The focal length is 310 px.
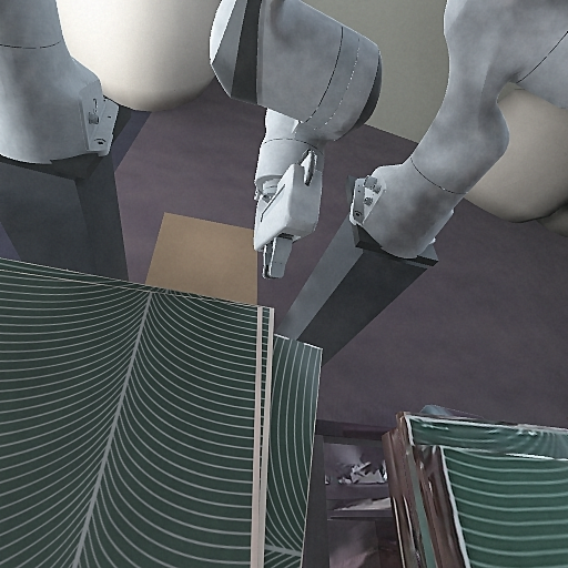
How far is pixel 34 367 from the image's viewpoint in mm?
323

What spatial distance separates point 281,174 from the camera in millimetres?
375

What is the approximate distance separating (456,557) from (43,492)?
1.152 feet

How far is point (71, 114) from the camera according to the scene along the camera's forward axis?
43.0 centimetres

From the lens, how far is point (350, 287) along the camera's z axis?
0.656 meters

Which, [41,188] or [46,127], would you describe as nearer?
[46,127]

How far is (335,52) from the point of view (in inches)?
11.50

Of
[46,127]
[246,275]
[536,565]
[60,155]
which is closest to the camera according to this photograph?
[536,565]

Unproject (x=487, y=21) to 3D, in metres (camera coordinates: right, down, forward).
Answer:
(0.227, -0.292, 0.345)

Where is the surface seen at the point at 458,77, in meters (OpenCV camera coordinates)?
(0.225, -0.266, 0.398)

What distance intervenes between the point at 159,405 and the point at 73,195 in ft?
1.186

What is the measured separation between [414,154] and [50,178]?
22.02 inches

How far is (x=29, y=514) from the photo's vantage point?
260 mm

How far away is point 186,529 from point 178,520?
0.011 meters

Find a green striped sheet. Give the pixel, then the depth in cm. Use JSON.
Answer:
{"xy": [41, 271], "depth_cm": 38.6}

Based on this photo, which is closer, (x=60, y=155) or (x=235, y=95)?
(x=235, y=95)

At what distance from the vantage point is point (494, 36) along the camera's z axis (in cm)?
34.8

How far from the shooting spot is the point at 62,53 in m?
0.395
